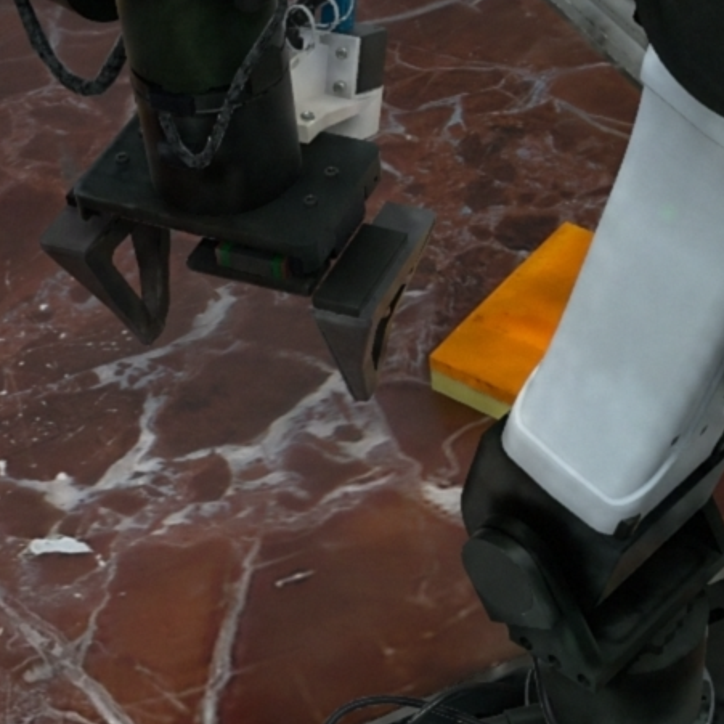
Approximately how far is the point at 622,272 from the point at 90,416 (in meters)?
0.393

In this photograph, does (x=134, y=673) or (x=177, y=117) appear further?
(x=134, y=673)

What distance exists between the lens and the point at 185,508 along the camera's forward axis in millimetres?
871

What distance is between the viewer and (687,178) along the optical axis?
21.26 inches

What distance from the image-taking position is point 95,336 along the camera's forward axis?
959 millimetres

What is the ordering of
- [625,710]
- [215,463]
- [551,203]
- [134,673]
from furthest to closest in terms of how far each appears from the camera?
1. [551,203]
2. [215,463]
3. [134,673]
4. [625,710]

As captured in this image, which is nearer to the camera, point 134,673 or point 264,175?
point 264,175

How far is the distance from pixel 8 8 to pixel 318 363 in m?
0.370

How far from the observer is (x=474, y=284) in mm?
971

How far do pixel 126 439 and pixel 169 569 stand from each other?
8.4cm

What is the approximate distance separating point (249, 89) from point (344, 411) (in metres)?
0.247

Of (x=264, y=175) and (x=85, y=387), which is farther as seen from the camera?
(x=85, y=387)

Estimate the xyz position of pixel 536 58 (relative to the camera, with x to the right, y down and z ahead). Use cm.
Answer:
(9.7, -16.9, 111.0)

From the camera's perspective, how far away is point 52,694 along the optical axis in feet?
2.622

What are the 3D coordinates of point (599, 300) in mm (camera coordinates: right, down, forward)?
(72, -18, 599)

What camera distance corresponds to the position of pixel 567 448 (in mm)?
642

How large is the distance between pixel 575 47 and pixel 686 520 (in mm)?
470

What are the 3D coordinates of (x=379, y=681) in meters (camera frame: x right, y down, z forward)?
(0.007, 0.128, 0.795)

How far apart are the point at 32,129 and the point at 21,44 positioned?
3.36 inches

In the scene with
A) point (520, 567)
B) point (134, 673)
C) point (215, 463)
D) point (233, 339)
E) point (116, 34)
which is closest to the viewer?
point (520, 567)

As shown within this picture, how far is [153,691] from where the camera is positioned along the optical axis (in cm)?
79.7

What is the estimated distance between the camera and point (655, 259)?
57.0 centimetres

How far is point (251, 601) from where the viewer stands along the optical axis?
2.721 ft
